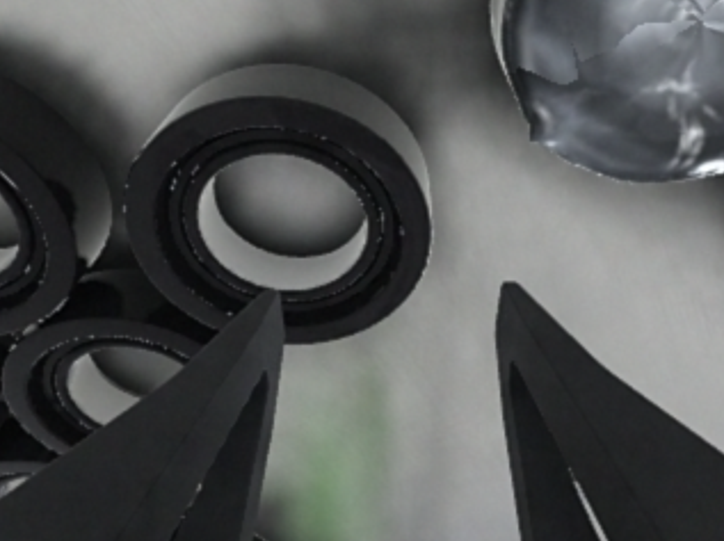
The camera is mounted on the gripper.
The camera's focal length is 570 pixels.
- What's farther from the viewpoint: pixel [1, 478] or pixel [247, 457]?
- When pixel [1, 478] and pixel [247, 457] are compared by camera distance, the farther is pixel [1, 478].
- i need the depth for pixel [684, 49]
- Pixel [684, 49] lies at roughly 10.1 cm from the camera.
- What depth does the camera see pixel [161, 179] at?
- In camera coordinates, pixel [161, 179] has a depth of 12.9 cm.
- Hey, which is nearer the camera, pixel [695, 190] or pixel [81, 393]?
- For pixel [695, 190] versus pixel [81, 393], closer to the camera is pixel [695, 190].
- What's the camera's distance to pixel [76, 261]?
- In camera coordinates, pixel [76, 261] has a depth of 14.7 cm.
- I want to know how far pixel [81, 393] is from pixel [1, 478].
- Pixel [81, 393] and pixel [1, 478] sit about 5.3 cm from each other.
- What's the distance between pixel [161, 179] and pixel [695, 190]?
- Measured in 3D, the distance from pixel [161, 179] to pixel [695, 190] is 13.6 cm.
